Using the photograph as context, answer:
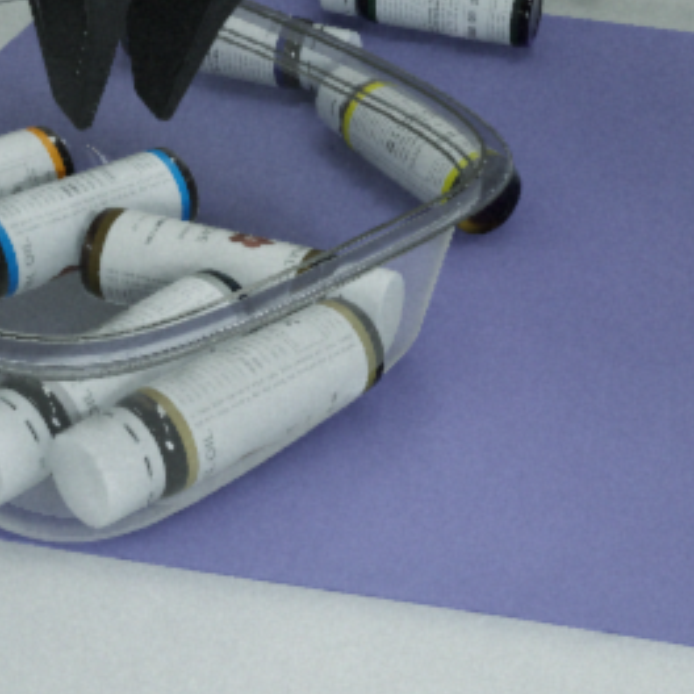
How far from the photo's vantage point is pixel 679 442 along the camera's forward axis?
384 mm

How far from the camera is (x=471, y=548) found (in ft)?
1.152

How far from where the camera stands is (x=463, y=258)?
1.491 feet

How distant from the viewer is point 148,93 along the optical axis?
384 millimetres

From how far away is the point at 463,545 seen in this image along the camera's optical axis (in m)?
0.352

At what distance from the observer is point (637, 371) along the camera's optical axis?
409 mm

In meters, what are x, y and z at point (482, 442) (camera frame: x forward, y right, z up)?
(0.383, 0.031, -0.022)

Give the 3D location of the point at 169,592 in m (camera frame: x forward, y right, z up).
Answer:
(0.341, -0.035, -0.049)

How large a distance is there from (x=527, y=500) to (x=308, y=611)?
5.8cm

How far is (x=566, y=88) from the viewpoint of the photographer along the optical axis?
555 mm

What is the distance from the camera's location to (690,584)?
342 millimetres

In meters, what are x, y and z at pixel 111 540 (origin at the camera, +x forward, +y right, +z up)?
(0.351, -0.048, -0.040)

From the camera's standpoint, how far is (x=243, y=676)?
32.2 cm
